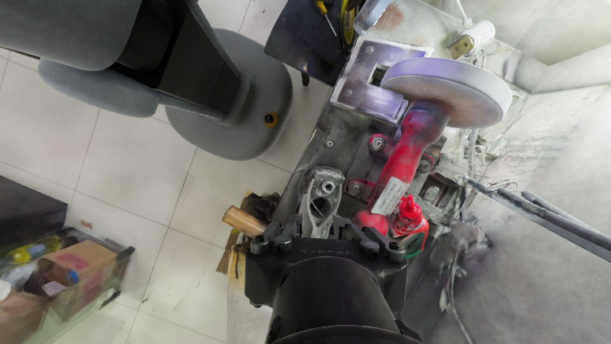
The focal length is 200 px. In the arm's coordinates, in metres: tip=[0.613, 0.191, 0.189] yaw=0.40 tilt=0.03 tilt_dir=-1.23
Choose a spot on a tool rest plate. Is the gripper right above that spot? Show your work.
Tool rest plate: pixel (347, 89)
Where the gripper would land: (315, 196)
Gap right in the picture ≈ 0.036 m
Gap up in the picture ≈ 0.164 m
Picture right, in the arm's axes = (cos(yaw), sin(yaw)) = (cos(0.40), sin(0.40)) = (0.921, 0.389)
Picture up, in the arm's axes = (-sin(yaw), cos(yaw)) = (-0.389, 0.921)
Move = gap right × picture right + gap up × picture up = 0.036 × (0.921, 0.389) + 0.164 × (-0.389, 0.921) = (-0.031, 0.165) m
Target = tip + move = (0.613, 0.191) + (-0.031, 0.165) = (0.582, 0.356) m
Length of the move = √((-0.031)² + 0.165²) = 0.168 m
Lined up (within 0.02 m)? 0.168 ≥ 0.02, so no
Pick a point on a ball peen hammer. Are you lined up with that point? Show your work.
Ball peen hammer: pixel (241, 216)
Where the gripper would land: (315, 196)
Gap right in the picture ≈ -0.119 m
Gap up in the picture ≈ -0.038 m
Picture right, in the arm's axes = (cos(yaw), sin(yaw)) = (cos(0.40), sin(0.40)) = (0.921, 0.389)
Picture up, in the arm's axes = (-sin(yaw), cos(yaw)) = (-0.389, 0.921)
Move = gap right × picture right + gap up × picture up = -0.119 × (0.921, 0.389) + (-0.038) × (-0.389, 0.921) = (-0.095, -0.081) m
Target = tip + move = (0.613, 0.191) + (-0.095, -0.081) = (0.518, 0.110) m
Length of the move = √((-0.095)² + (-0.081)²) = 0.125 m
Lined up (within 0.02 m)? 0.125 ≥ 0.02, so no
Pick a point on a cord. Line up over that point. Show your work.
Cord: pixel (452, 279)
Where the gripper would land: (315, 196)
Gap right in the picture ≈ 0.194 m
Gap up in the picture ≈ -0.095 m
Picture right, in the arm's axes = (cos(yaw), sin(yaw)) = (cos(0.40), sin(0.40)) = (0.921, 0.389)
Picture up, in the arm's axes = (-sin(yaw), cos(yaw)) = (-0.389, 0.921)
Move = gap right × picture right + gap up × picture up = 0.194 × (0.921, 0.389) + (-0.095) × (-0.389, 0.921) = (0.216, -0.012) m
Target = tip + move = (0.613, 0.191) + (0.216, -0.012) = (0.829, 0.179) m
Length of the move = √(0.216² + (-0.012)²) = 0.216 m
Lined up before the move (within 0.02 m)? 0.216 ≥ 0.02, so no
